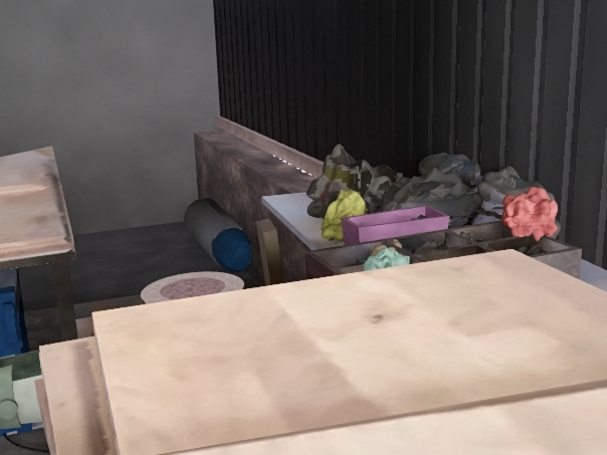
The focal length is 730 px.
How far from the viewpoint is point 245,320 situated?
1.361 ft

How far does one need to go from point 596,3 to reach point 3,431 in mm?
2155

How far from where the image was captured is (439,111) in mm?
2206

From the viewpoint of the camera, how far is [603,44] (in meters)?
1.55

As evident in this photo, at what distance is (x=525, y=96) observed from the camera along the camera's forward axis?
1819 millimetres

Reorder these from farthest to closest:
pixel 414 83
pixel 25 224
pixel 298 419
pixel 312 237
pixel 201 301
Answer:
pixel 414 83, pixel 312 237, pixel 25 224, pixel 201 301, pixel 298 419

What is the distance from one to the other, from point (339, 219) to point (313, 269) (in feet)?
1.18

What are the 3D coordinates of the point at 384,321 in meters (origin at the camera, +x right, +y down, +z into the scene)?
(0.045, 0.053, 0.409)

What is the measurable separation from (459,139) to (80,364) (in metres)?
1.84

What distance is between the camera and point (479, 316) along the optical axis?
0.41 metres

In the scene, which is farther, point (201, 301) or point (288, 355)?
point (201, 301)

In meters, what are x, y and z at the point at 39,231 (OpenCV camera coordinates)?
(-0.574, 0.009, 1.556)

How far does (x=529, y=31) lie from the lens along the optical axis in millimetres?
1774

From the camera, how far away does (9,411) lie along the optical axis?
2.134 feet

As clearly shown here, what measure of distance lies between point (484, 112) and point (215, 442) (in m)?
1.82

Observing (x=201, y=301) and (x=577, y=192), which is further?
(x=577, y=192)

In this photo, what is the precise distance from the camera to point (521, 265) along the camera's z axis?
49.2 centimetres
